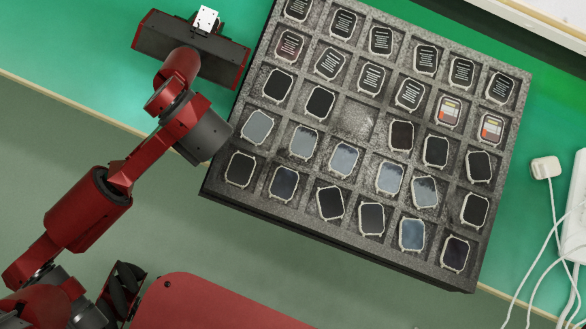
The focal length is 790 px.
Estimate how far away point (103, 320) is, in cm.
104.9
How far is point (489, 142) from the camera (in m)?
1.250
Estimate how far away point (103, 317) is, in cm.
105.5
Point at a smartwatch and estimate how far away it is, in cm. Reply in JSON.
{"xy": [403, 141], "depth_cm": 122.8}
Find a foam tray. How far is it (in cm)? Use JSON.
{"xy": [205, 196], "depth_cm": 121.2}
